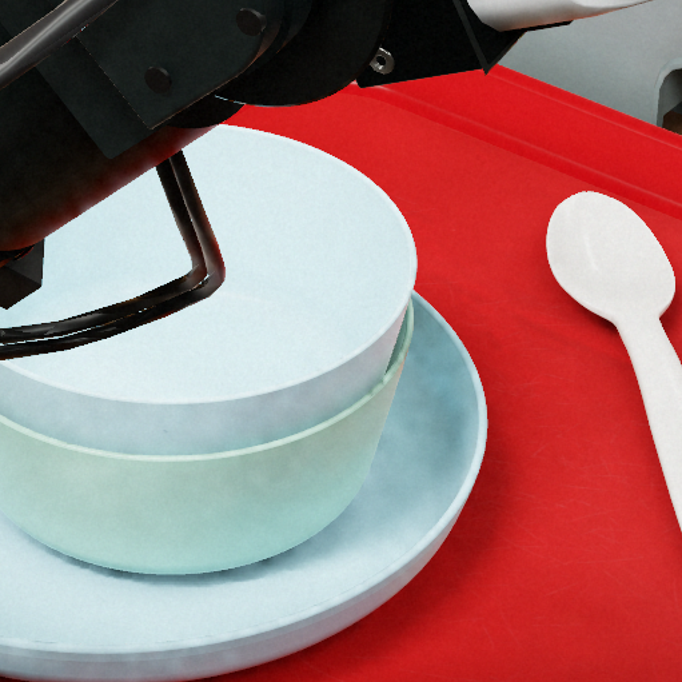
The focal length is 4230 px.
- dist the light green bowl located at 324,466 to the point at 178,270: 3.8 inches
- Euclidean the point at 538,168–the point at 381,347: 7.5 inches
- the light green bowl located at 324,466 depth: 40.1 inches
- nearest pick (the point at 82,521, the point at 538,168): the point at 82,521
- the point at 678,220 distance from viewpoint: 46.0 inches
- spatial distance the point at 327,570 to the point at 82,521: 2.5 inches
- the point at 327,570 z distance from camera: 40.9 inches
